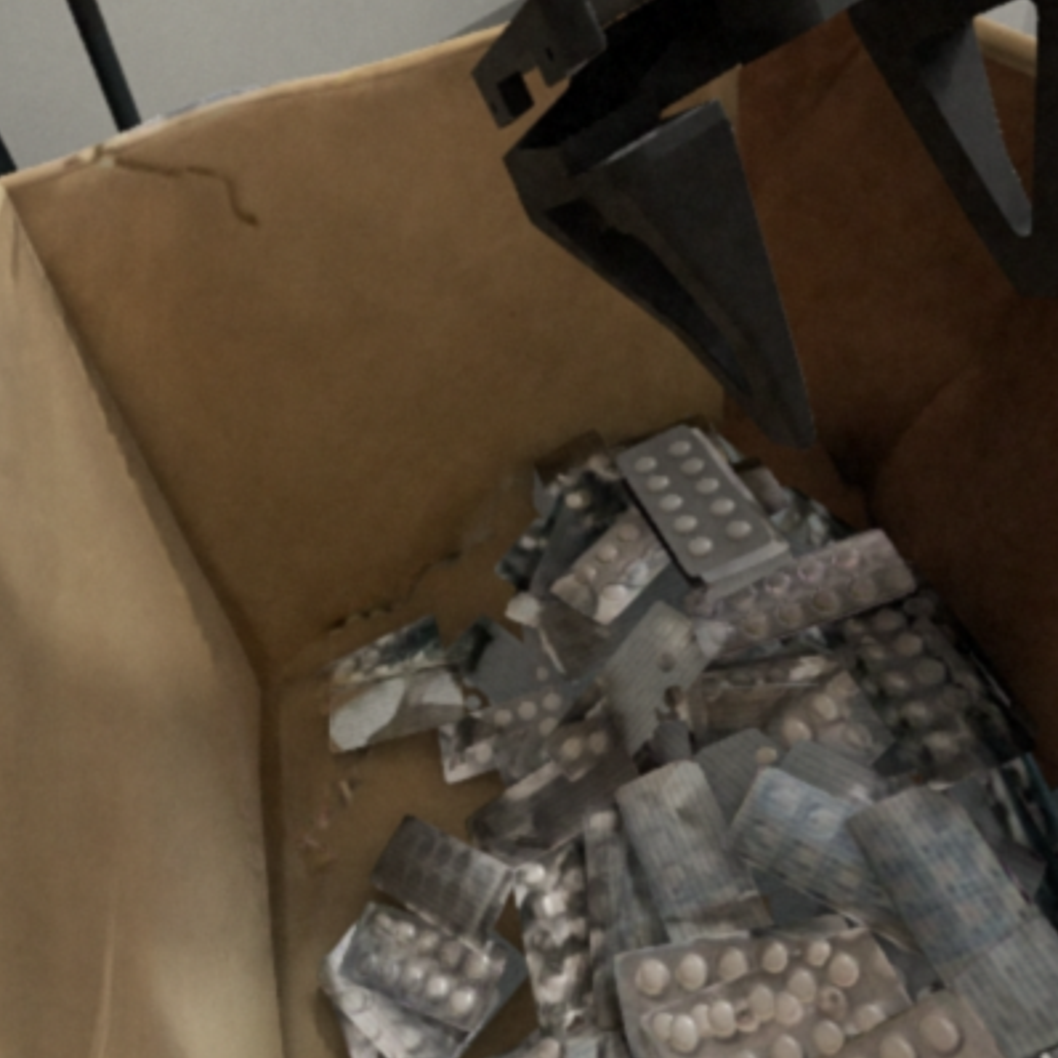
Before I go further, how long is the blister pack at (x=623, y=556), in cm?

About 4.8 centimetres.

